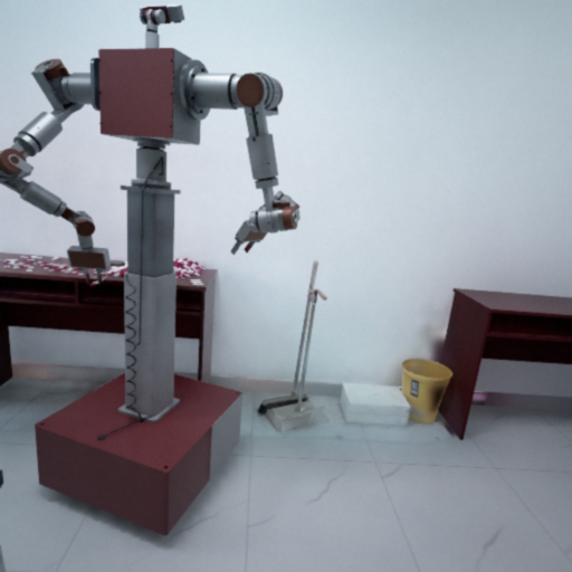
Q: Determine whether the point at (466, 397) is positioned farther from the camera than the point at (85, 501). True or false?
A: true
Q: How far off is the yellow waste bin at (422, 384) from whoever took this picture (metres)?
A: 2.18
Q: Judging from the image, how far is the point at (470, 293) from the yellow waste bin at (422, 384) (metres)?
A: 0.59
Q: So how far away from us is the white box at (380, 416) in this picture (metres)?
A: 2.19
